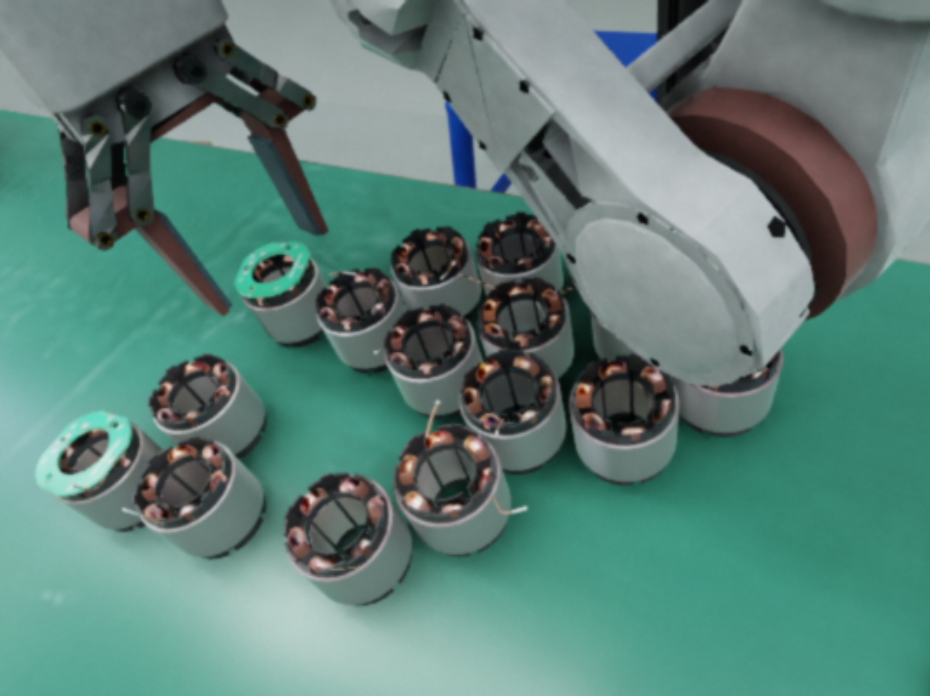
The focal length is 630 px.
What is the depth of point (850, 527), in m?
0.25
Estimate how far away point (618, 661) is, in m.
0.23
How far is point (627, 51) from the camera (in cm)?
108.6
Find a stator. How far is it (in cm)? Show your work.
Location: (601, 388)
Opposite edges: (623, 354), (623, 484)
Size in the image = 484 - 354 = 130 px
True size ≈ 5.5 cm
Depth = focal length * true size / size in the image = 630 * 5.5 / 130 = 26.7 cm
